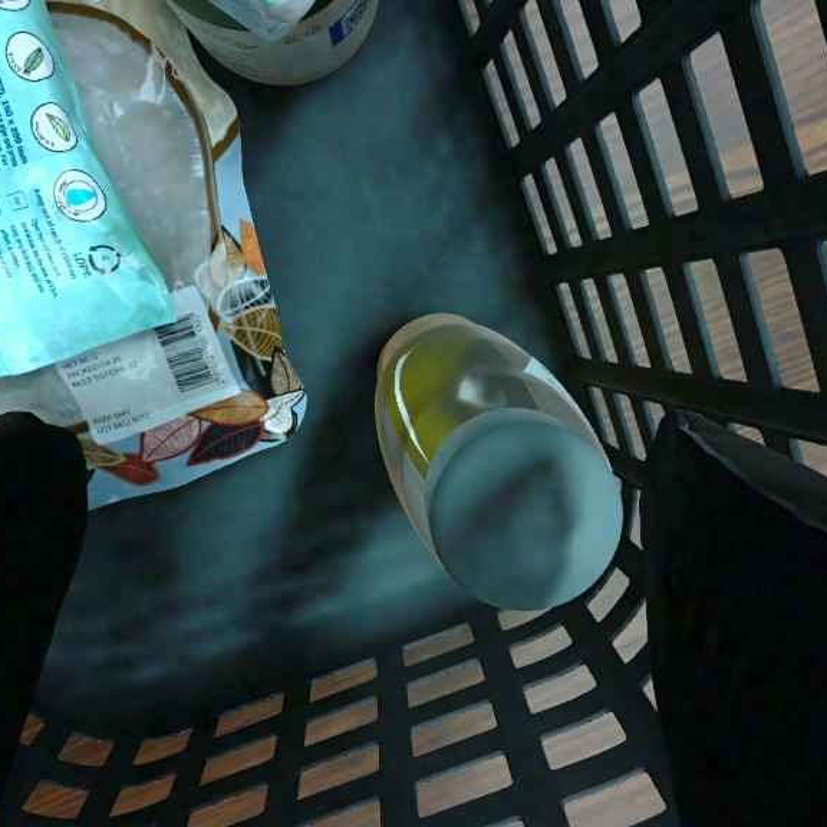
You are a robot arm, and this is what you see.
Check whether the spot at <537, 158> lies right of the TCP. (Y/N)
Y

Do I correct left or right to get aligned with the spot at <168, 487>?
left

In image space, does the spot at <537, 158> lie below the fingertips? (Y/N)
N

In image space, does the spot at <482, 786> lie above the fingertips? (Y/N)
N

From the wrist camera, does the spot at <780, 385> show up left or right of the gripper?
right

